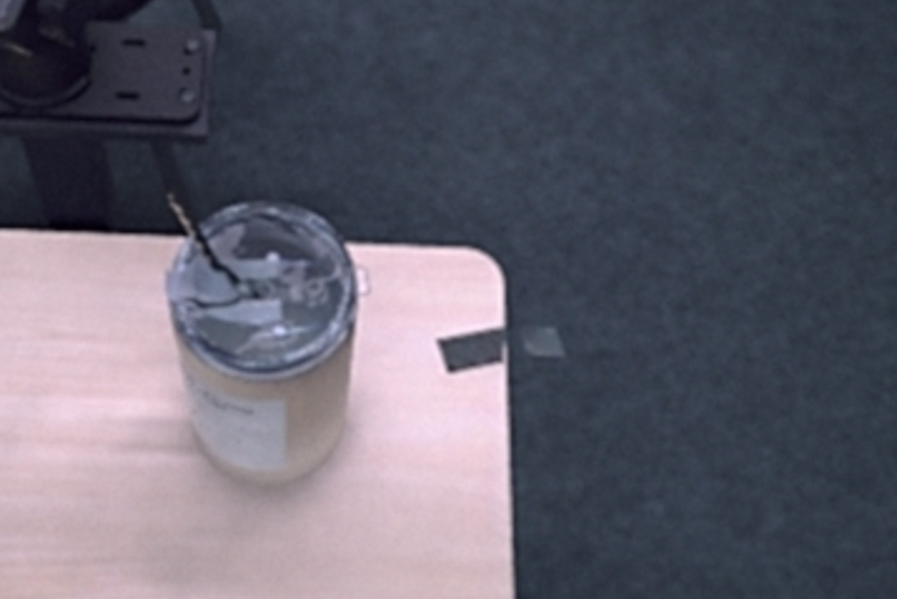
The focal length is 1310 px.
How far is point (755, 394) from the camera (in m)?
1.41
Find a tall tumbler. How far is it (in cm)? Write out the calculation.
Position in the image: (249, 429)
Edges: (186, 397), (348, 390)
Size in the image = sqrt((348 - 186)^2 + (397 - 390)^2) = 162 px
Actual size: about 8.1 cm
Depth = focal length * actual size / size in the image = 1310 * 8.1 / 162 = 65.5 cm
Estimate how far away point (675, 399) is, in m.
1.41
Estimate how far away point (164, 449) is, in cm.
73.0
